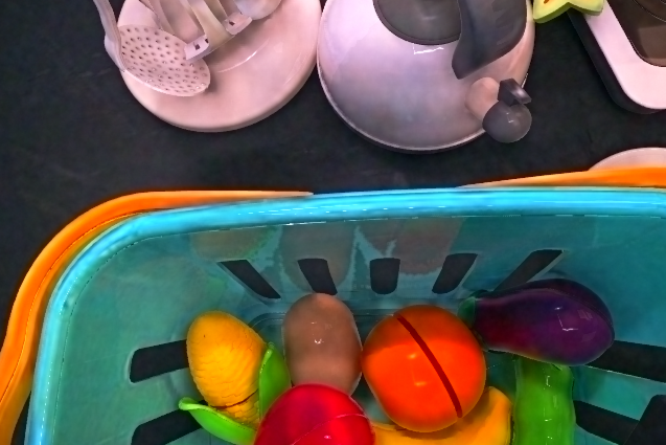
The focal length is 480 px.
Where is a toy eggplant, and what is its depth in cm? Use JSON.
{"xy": [573, 331], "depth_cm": 19.3}
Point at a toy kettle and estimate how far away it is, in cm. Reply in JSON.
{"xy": [384, 110], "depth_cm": 25.3}
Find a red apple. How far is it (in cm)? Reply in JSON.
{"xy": [343, 443], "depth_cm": 19.2}
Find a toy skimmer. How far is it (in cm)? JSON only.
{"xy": [166, 68], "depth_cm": 28.2}
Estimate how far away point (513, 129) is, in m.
0.221
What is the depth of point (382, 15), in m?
0.235
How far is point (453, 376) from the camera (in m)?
0.210
